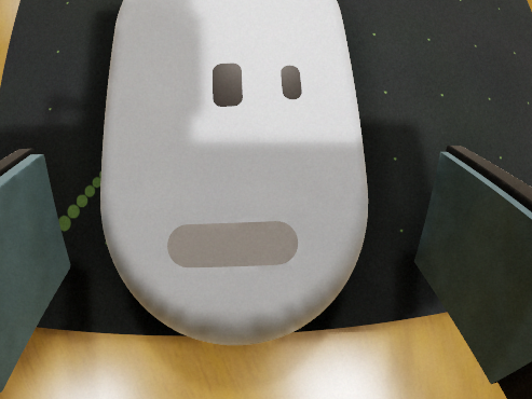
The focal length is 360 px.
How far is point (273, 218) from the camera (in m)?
0.066
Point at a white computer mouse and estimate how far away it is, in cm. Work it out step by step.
Pixel: (246, 26)
Endpoints: (102, 141), (362, 141)
Apparent span = 362 - 102 = 260 px
Actual span ~ 5.2 cm
Distance from the camera = focal length * actual span / apparent span = 360 * 5.2 / 260 = 7.2 cm
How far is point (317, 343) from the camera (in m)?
0.089
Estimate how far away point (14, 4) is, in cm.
10.5
